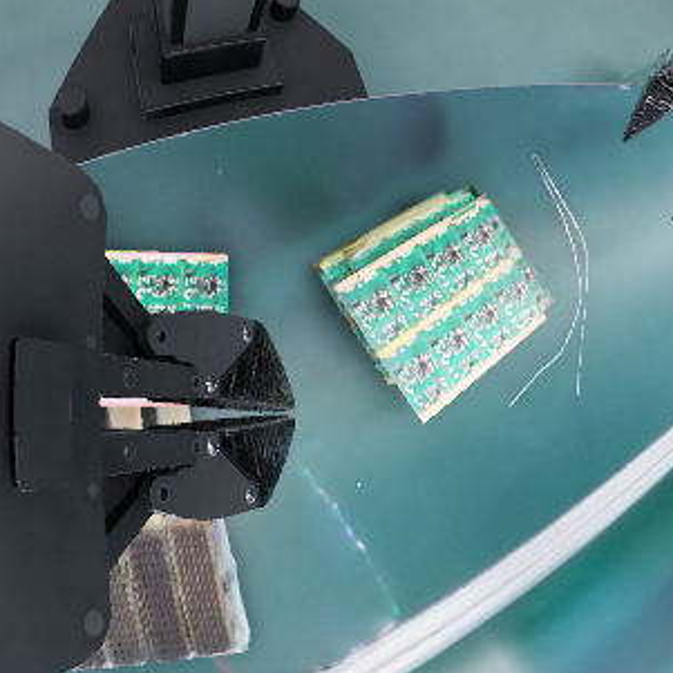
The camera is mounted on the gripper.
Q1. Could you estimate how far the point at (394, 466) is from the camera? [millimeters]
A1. I'd say 353 millimeters.

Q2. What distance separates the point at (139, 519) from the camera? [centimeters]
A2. Depth: 10.9 centimeters.

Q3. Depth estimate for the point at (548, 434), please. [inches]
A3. Its depth is about 15.5 inches.

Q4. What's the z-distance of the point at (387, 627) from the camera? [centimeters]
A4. Somewhere near 33.4 centimeters.

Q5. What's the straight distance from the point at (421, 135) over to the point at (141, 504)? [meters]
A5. It comes to 0.367 meters.

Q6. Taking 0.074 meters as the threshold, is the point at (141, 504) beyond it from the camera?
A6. Yes

